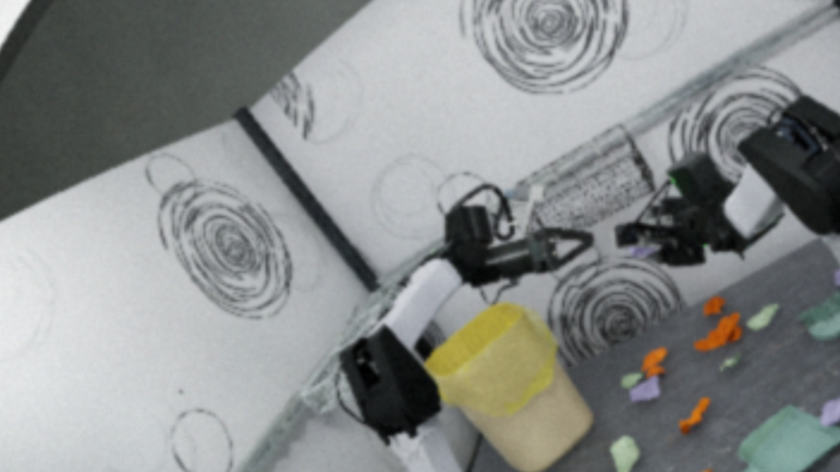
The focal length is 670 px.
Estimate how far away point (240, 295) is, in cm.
120.2
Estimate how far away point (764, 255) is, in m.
1.408
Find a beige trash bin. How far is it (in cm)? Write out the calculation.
Location: (551, 413)
Edges: (493, 443), (575, 388)
Size in pixels = √((575 - 493)² + (443 - 388)²) = 99 px
Actual size ≈ 18.5 cm
Depth = focal length × actual size / size in pixels = 670 × 18.5 / 99 = 125.2 cm
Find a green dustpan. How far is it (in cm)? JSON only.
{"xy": [771, 451], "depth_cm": 89.4}
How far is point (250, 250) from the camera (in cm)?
128.3
